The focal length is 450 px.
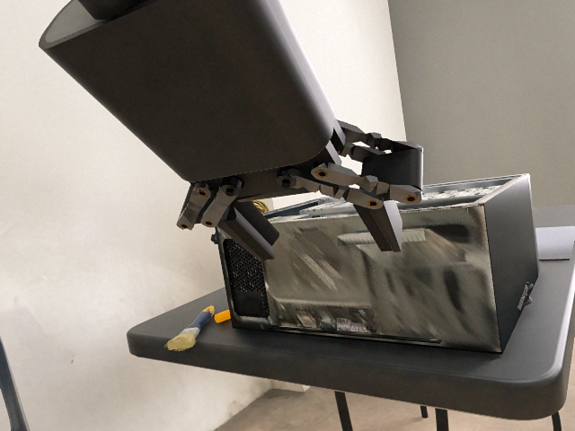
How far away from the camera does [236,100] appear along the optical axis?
18.4 centimetres

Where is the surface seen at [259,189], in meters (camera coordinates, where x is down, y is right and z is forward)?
(-0.014, -0.016, 0.253)

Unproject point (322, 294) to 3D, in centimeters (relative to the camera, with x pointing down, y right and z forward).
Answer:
(11.3, 5.0, 64.2)

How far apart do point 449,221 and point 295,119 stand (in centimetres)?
38.0

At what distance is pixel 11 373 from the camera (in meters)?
1.145

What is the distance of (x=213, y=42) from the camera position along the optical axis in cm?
16.2

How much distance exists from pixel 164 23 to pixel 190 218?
5.88 inches

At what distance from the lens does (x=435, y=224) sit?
533mm

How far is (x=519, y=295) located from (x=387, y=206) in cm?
46.8

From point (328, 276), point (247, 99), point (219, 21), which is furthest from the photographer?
point (328, 276)

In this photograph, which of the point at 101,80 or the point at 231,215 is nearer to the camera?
the point at 101,80

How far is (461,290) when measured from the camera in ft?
1.734

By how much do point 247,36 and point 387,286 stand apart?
18.50 inches

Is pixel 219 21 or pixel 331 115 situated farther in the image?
pixel 331 115

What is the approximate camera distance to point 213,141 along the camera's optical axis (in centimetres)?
21.0

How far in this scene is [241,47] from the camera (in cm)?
16.4

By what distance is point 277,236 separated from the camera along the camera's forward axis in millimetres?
335

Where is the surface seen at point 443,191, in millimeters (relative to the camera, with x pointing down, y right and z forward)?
(-44, 287, 836)

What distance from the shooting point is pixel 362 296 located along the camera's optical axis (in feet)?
1.988

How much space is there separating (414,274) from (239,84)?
0.438 meters

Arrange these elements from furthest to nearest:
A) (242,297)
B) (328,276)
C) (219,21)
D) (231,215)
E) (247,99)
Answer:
1. (242,297)
2. (328,276)
3. (231,215)
4. (247,99)
5. (219,21)

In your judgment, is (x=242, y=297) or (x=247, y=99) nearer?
(x=247, y=99)

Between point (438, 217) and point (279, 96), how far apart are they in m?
0.393
